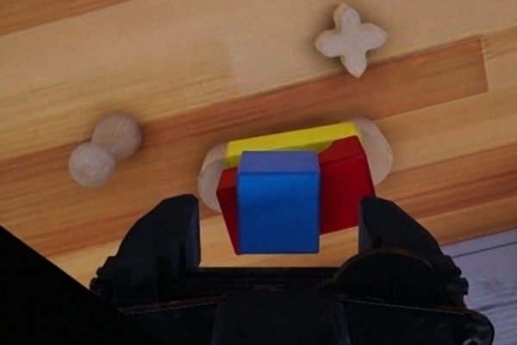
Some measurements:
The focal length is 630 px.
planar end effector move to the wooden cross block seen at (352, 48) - Right: 3.5 centimeters; up: 4.7 centimeters.
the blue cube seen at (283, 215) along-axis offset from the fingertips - 0.7 centimeters.
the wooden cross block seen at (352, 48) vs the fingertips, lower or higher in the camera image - Higher.
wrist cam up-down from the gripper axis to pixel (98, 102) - Up: 1.7 centimeters.
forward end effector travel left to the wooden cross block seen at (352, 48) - 9.9 centimeters.
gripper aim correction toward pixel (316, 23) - Right: 1.9 centimeters; up: 5.6 centimeters.
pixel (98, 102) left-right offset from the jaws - Left: 9.2 centimeters.
